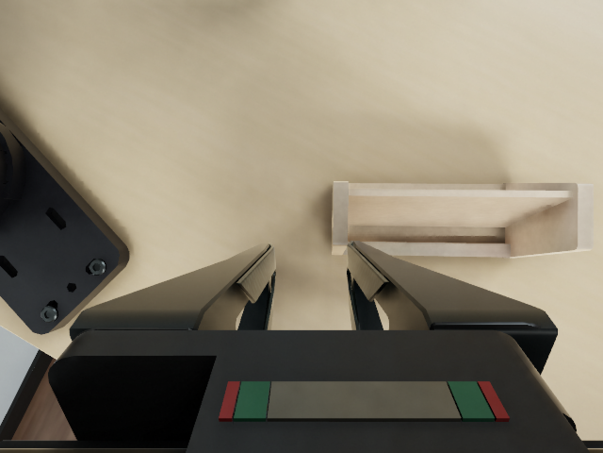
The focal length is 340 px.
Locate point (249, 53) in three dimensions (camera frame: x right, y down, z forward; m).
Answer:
(-0.031, -0.105, 0.207)

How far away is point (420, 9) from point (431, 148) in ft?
0.27

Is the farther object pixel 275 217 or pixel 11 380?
pixel 11 380

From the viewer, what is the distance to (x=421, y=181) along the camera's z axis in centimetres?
19.7

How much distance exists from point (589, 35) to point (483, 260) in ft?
0.47

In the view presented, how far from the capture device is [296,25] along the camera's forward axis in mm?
204

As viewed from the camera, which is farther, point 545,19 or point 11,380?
point 11,380

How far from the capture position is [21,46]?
0.22 meters

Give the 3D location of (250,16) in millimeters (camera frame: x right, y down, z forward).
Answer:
(-31, -127, 207)

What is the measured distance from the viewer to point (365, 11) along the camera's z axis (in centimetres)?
20.1

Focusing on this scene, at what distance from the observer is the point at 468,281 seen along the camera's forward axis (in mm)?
194

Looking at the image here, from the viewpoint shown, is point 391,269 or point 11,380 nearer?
point 391,269

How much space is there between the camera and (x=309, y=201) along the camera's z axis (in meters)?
0.20

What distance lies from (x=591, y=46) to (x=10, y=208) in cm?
34.7

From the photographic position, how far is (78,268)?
19.8cm

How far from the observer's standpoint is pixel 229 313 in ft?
0.24

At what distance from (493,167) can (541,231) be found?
0.05m
